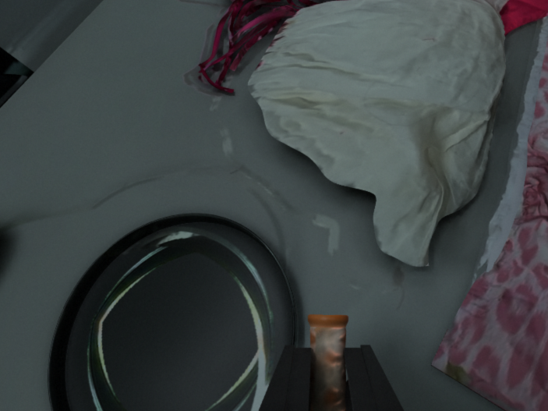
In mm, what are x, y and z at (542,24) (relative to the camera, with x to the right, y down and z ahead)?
(257, -174, 314)

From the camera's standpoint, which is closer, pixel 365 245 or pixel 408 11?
pixel 365 245

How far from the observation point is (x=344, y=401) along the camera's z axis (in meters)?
0.15

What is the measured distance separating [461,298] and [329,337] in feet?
0.45

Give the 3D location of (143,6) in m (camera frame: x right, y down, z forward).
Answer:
(-0.161, -0.251, 0.480)

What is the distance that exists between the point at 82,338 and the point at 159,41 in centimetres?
33.0

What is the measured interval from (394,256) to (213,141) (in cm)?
20.9

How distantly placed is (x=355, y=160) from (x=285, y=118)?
74 mm

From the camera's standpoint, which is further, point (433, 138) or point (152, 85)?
point (152, 85)

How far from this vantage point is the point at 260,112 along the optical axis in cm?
35.8

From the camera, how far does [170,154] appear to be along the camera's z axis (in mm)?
365

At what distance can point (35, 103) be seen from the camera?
449mm

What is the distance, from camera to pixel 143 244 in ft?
1.07

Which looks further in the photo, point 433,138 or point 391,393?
point 433,138

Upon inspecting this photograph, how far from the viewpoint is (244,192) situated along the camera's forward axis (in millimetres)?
324

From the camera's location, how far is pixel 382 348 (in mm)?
240

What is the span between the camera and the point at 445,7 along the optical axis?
0.30 meters
